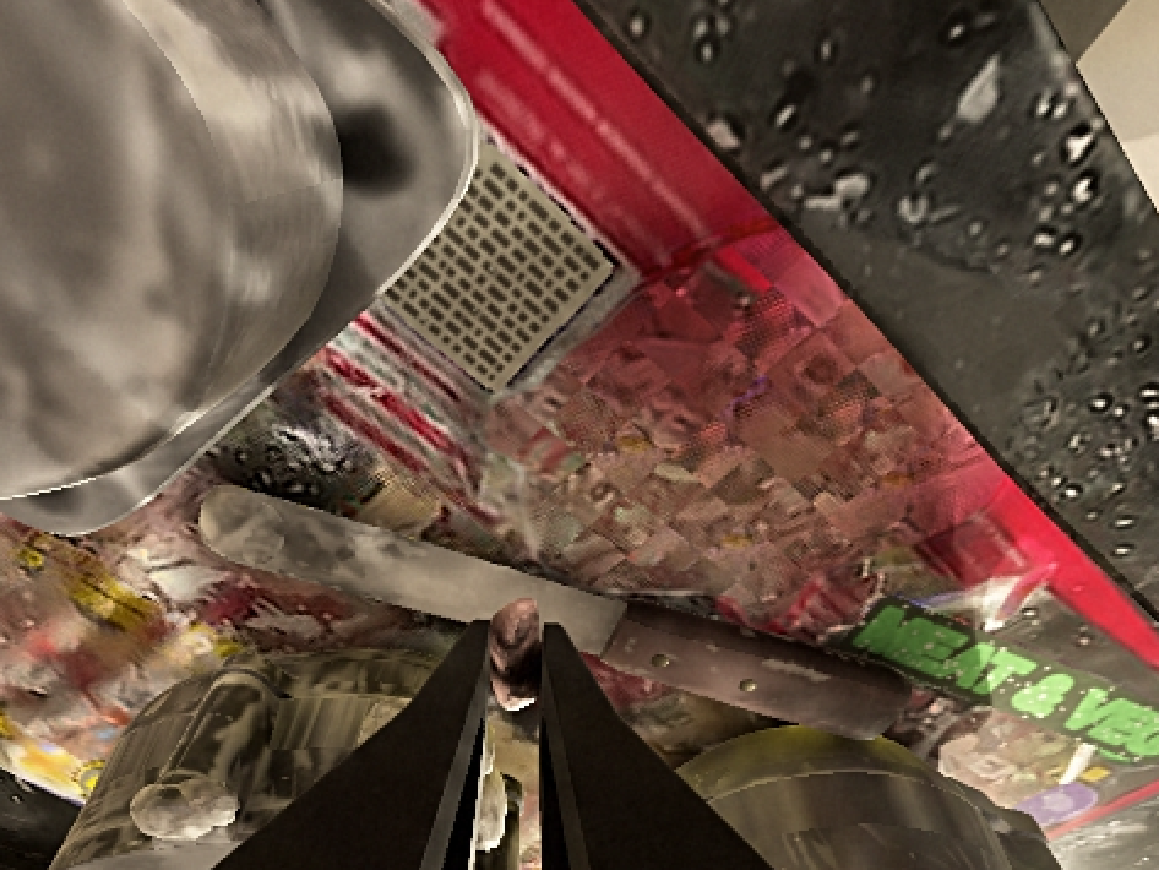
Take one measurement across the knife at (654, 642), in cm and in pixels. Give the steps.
Real size ≈ 19.8 cm
Edges: (198, 518), (903, 710)
Size in pixels = sqrt((903 - 198)^2 + (710 - 518)^2) = 731 px
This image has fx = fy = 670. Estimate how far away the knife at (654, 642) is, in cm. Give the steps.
Distance from the camera = focal length * real size / size in pixels = 670 * 19.8 / 731 = 18.1 cm
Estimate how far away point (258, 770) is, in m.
0.165
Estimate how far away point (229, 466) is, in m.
0.171
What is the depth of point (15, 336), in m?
0.074
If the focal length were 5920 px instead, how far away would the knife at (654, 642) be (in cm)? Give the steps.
Distance from the camera = focal length * real size / size in pixels = 5920 * 19.8 / 731 = 160.4 cm
